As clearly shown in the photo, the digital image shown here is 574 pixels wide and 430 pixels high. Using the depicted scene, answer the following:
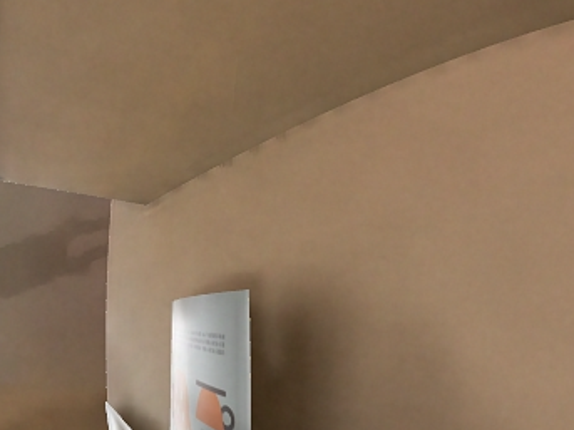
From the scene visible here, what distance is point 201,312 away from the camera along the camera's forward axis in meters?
0.183

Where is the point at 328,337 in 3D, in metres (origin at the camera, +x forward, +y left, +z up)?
(0.179, -0.022, -0.060)

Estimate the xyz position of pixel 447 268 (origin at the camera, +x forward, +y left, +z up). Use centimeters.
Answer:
(14.1, -6.5, -2.0)

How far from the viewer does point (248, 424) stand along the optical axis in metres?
0.135

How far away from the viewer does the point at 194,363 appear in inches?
7.19

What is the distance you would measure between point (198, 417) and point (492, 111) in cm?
20.0

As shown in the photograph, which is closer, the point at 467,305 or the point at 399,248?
the point at 467,305

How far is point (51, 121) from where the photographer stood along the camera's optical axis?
0.680 ft

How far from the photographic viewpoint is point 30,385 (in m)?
0.593

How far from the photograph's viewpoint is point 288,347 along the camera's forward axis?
199mm

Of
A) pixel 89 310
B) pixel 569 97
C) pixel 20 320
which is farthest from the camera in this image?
pixel 89 310

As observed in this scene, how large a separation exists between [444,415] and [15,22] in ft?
0.792

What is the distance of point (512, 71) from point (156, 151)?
0.237m

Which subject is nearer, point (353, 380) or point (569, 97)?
point (569, 97)

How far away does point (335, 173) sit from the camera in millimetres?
199

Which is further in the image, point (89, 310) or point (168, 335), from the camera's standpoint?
point (89, 310)

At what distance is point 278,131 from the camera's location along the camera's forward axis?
0.239 m

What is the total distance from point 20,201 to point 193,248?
0.654 m

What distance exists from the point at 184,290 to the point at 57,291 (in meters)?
0.583

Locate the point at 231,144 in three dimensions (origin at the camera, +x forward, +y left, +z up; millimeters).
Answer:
(260, 38, 50)

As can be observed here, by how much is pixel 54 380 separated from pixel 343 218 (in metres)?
0.770

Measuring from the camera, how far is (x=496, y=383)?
0.371 feet

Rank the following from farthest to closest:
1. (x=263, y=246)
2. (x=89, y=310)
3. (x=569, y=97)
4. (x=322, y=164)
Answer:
(x=89, y=310) > (x=263, y=246) > (x=322, y=164) > (x=569, y=97)
